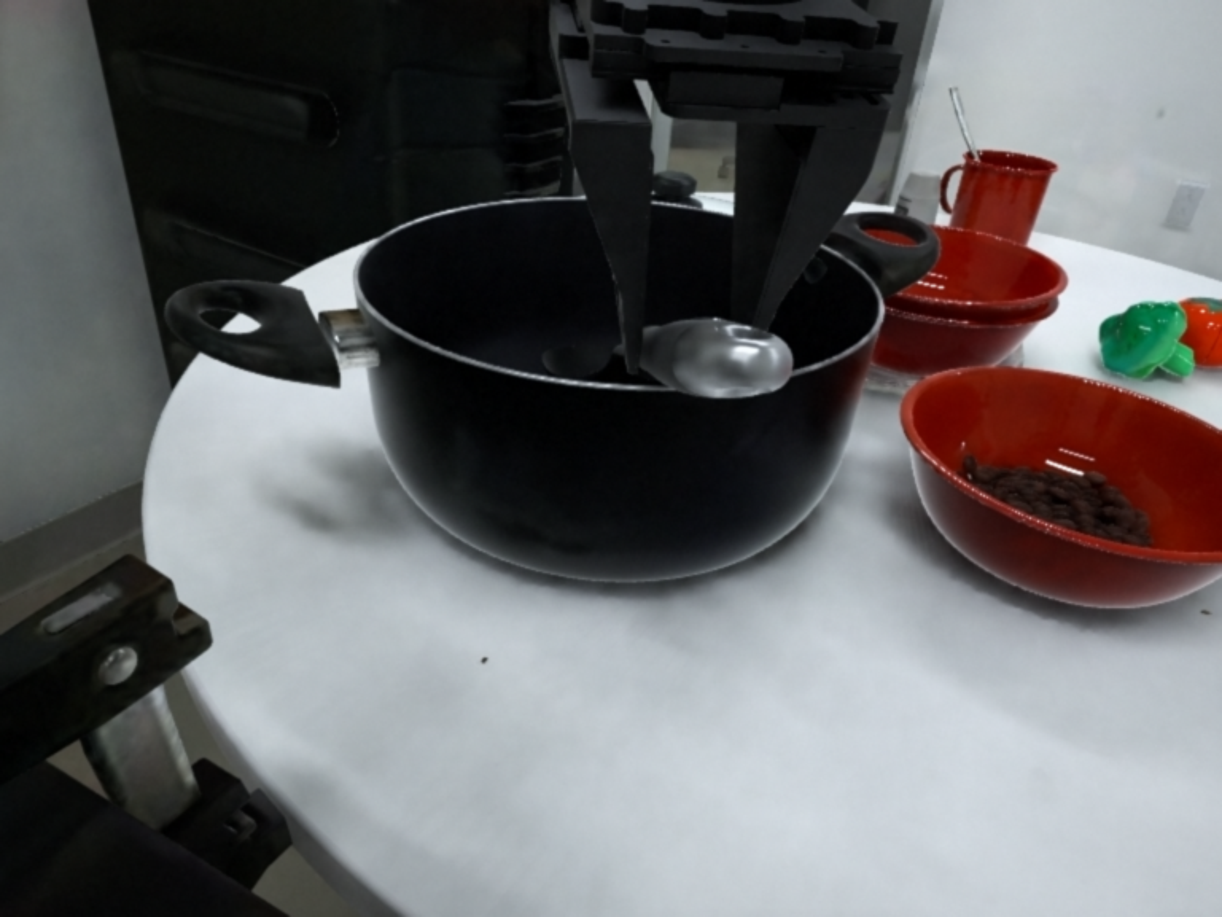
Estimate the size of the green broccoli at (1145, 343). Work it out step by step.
Physical size ~ 5.1 cm
Edge pixels: (1144, 301), (1147, 375)
Apparent size = sqrt((1147 - 1144)**2 + (375 - 301)**2) = 74 px
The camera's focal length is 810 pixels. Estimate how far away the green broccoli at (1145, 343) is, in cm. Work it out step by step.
Depth = focal length * physical size / apparent size = 810 * 5.1 / 74 = 55.8 cm
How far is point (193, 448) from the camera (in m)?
0.424
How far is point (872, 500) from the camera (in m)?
0.420
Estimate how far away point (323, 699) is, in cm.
29.1
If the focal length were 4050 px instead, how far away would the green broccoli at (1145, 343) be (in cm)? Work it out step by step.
Depth = focal length * physical size / apparent size = 4050 * 5.1 / 74 = 279.1 cm
